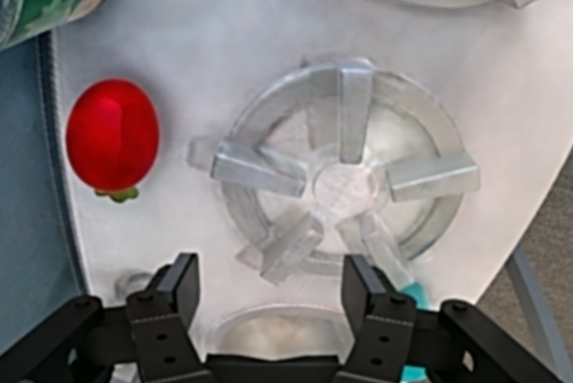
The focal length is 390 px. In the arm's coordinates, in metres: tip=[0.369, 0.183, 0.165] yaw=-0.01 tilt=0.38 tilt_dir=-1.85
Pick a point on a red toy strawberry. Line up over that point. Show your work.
Red toy strawberry: pixel (120, 146)
Where the gripper would land: (285, 184)
Gap right in the picture ≈ -0.069 m
Gap up in the picture ≈ 0.040 m
Picture right, in the arm's axes = (cos(yaw), sin(yaw)) = (cos(-0.01), sin(-0.01)) = (1.000, -0.010)
Picture up, in the arm's axes = (-sin(yaw), cos(yaw)) = (0.010, 1.000)
Move = gap right × picture right + gap up × picture up = -0.069 × (1.000, -0.010) + 0.040 × (0.010, 1.000) = (-0.069, 0.041) m
New position = tip + move = (0.369, 0.183) + (-0.069, 0.041) = (0.300, 0.224) m
Distance to move = √((-0.069)² + 0.041²) = 0.080 m
Already lined up (within 0.02 m)? 0.080 ≥ 0.02, so no
